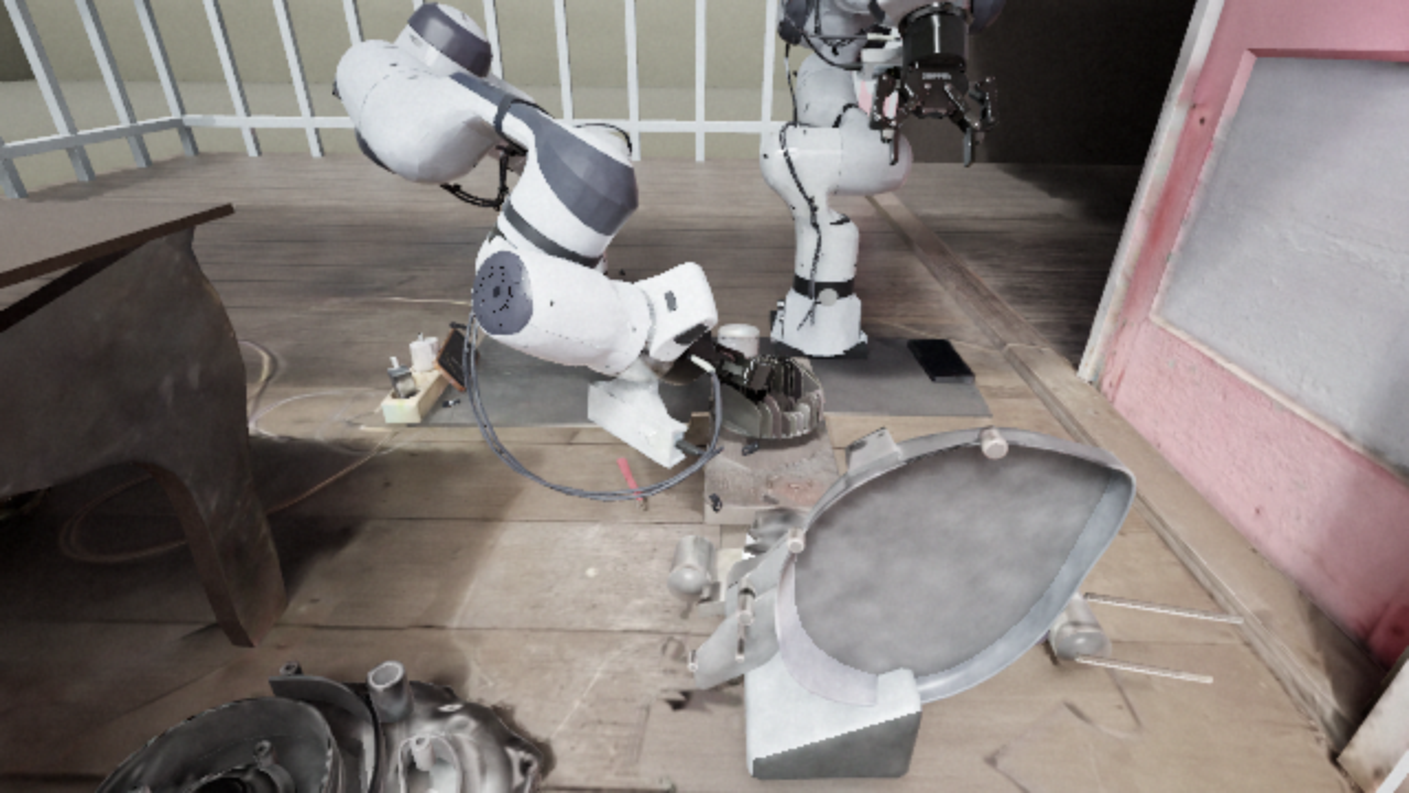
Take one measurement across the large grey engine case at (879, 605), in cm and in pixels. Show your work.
Real size ≈ 34.4 cm
Endpoints: (689, 665), (1118, 532)
Size in the image = √((1118 − 689)² + (665 − 532)²) = 449 px
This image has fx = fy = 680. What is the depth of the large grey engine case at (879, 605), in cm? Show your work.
Depth = focal length × real size ÷ size in the image = 680 × 34.4 ÷ 449 = 52.1 cm
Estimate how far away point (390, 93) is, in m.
0.69
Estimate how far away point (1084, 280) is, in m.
1.70
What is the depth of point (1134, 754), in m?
0.59
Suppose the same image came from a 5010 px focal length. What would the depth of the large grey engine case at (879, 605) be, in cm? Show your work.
Depth = focal length × real size ÷ size in the image = 5010 × 34.4 ÷ 449 = 383.8 cm
